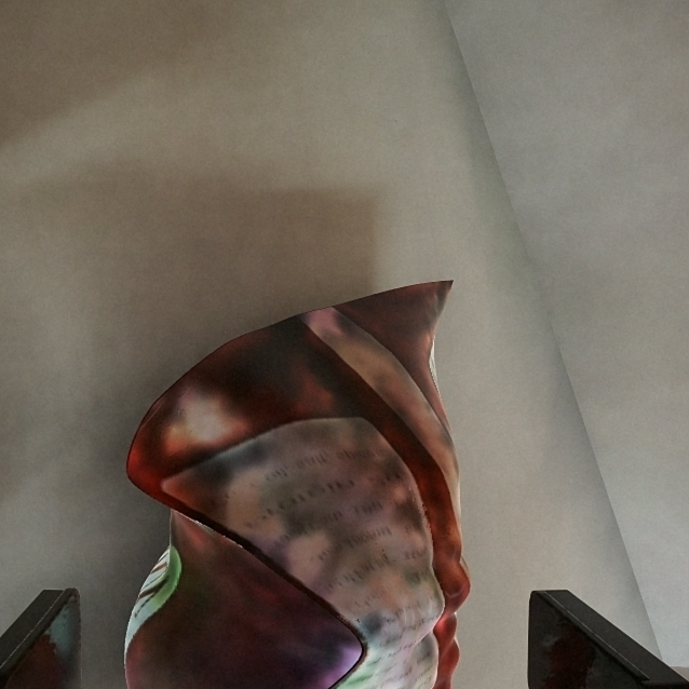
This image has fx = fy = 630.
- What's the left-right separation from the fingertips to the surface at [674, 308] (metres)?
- Right 0.152 m.
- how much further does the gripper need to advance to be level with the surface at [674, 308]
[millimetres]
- 110 mm.
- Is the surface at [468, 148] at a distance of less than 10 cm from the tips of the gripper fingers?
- Nope.
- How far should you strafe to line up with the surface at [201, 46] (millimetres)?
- Left 23 mm.
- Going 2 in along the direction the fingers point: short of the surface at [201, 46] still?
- Nope.
